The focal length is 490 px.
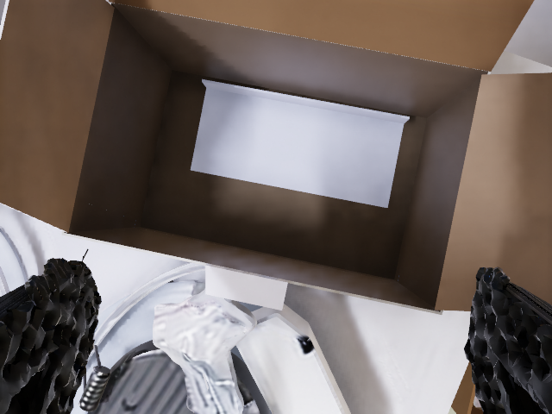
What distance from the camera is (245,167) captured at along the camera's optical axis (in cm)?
21.9

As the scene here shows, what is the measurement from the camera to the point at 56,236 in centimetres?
22.7

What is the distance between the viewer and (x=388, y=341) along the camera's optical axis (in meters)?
0.219

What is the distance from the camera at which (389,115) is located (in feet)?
0.675

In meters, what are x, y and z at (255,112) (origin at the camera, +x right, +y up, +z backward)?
(-0.009, 0.043, -0.219)

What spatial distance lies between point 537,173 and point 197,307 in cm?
11.9

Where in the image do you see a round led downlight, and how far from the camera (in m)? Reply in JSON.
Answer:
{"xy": [184, 267], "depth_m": 0.206}

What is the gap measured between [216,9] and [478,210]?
0.098 meters

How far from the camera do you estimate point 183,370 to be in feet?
0.632

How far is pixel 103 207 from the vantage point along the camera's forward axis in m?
0.177

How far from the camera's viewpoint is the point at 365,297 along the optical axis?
147 mm

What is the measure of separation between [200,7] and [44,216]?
7.7 centimetres

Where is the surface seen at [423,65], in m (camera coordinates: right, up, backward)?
(0.046, 0.044, -0.152)

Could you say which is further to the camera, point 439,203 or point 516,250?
point 439,203

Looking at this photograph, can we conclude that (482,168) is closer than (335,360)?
Yes

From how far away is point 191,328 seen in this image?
7.13 inches

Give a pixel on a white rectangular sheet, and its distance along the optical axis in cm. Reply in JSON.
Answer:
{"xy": [275, 125], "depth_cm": 21.9}

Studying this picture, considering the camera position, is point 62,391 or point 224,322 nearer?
point 62,391

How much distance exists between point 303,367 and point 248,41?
120mm
